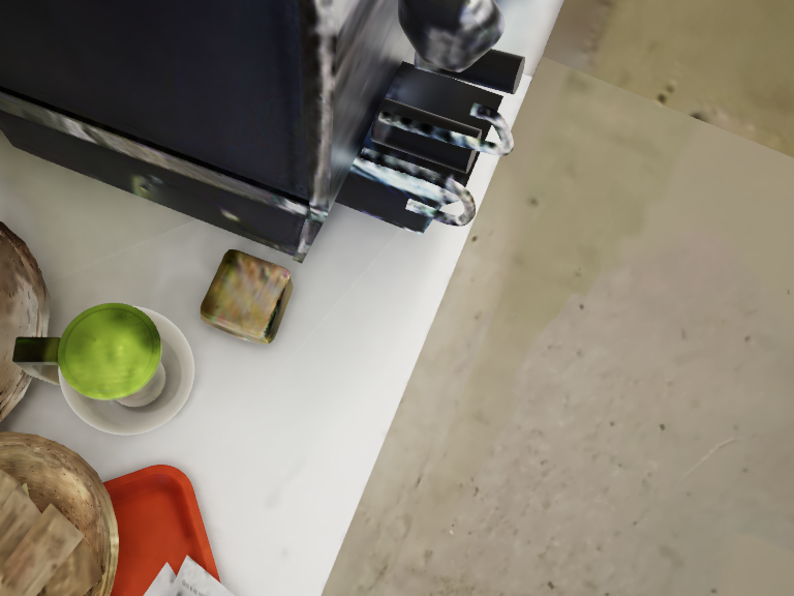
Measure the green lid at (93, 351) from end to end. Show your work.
True size ≈ 8.5 cm
Endpoints: (57, 351), (162, 351)
Size in the image = 162 - 57 = 105 px
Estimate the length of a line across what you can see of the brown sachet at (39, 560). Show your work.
True size ≈ 3.8 cm
Endpoints: (19, 544), (54, 572)
Size in the image = √((54 - 19)² + (572 - 544)²) = 45 px
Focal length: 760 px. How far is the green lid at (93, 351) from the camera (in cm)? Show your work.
Distance from the camera = focal length · true size / size in the image = 760 · 8.5 / 105 = 61.5 cm
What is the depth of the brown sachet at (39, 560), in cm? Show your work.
Distance from the camera = focal length · true size / size in the image = 760 · 3.8 / 45 = 64.2 cm
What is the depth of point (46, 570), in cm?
62.1
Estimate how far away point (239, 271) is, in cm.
75.6
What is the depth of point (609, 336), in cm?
178.9
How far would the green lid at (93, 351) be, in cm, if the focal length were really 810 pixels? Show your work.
Distance from the camera = focal length · true size / size in the image = 810 · 8.5 / 105 = 65.6 cm
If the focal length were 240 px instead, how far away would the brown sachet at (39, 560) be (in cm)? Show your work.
Distance from the camera = focal length · true size / size in the image = 240 · 3.8 / 45 = 20.3 cm
